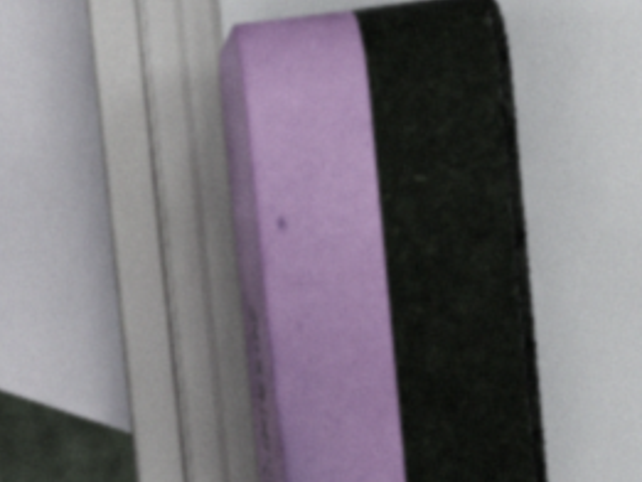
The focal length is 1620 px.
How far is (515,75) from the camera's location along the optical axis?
21.4 centimetres

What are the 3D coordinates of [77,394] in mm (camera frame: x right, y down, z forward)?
(-34, 21, 222)

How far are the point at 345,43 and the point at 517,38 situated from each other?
0.054 meters

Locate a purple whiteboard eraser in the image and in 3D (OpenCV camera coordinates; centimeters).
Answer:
(335, 340), at (0.1, 1.0, 16.5)

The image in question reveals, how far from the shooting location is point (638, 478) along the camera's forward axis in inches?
8.59

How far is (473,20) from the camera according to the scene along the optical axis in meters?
0.167

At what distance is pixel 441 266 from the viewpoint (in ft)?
0.543

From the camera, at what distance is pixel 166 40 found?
0.209 m

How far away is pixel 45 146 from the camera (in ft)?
0.722

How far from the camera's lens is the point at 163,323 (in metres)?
0.210

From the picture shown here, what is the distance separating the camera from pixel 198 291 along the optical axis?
211 mm

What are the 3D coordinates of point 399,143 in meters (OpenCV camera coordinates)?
(0.008, -0.010, 0.164)

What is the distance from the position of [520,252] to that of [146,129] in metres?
0.062
